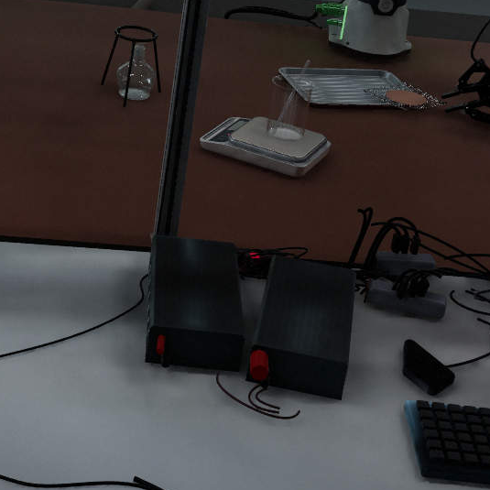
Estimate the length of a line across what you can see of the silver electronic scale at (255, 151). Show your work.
Actual size: about 20.0 cm
Opposite edges: (215, 127), (321, 159)
Size in pixels = sqrt((321 - 215)^2 + (159 - 127)^2) = 111 px
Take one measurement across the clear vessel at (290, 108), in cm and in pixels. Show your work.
Actual size: about 11.9 cm
Opposite edges: (286, 141), (294, 76)
Size in pixels = sqrt((294 - 286)^2 + (141 - 76)^2) = 65 px
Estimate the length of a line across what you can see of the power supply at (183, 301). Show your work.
Actual size: about 12.1 cm
Opposite edges: (147, 300), (241, 305)
Size in pixels = sqrt((241 - 147)^2 + (305 - 300)^2) = 94 px
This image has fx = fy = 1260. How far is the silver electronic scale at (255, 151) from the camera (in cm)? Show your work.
Depth = focal length * actual size / size in pixels = 1260 * 20.0 / 111 = 227.0 cm
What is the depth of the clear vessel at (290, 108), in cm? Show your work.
Depth = focal length * actual size / size in pixels = 1260 * 11.9 / 65 = 230.7 cm
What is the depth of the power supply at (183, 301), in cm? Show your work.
Depth = focal length * actual size / size in pixels = 1260 * 12.1 / 94 = 162.2 cm
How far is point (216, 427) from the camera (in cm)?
146.5
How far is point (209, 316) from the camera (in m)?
1.588
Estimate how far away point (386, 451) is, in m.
1.463
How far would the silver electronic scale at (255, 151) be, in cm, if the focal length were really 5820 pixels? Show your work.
Depth = focal length * actual size / size in pixels = 5820 * 20.0 / 111 = 1048.6 cm
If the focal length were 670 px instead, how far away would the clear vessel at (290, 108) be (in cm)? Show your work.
Depth = focal length * actual size / size in pixels = 670 * 11.9 / 65 = 122.7 cm
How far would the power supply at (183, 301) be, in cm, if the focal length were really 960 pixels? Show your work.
Depth = focal length * actual size / size in pixels = 960 * 12.1 / 94 = 123.6 cm
